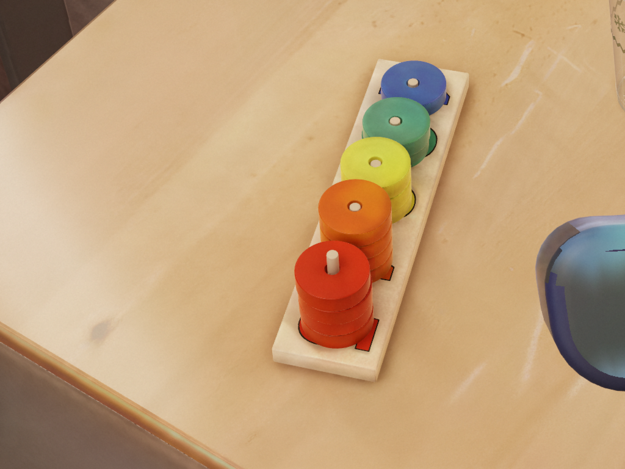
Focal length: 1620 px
> Could you check which is nearer to the camera, the red disc at pixel column 314, row 258 or the surface at column 487, row 51? Reply in plain English.
That would be the red disc at pixel column 314, row 258.
> For the wooden peg board at pixel column 344, row 364 and the surface at column 130, row 56, which is farther from the camera? Reply in plain English.
The surface at column 130, row 56 sits farther back.
> Measure the straight-line distance from the orange disc at pixel column 373, row 222 to the wooden peg board at pixel column 344, row 364. (Unit: inches) Reply in plain English.
Best guess: 2.8in.
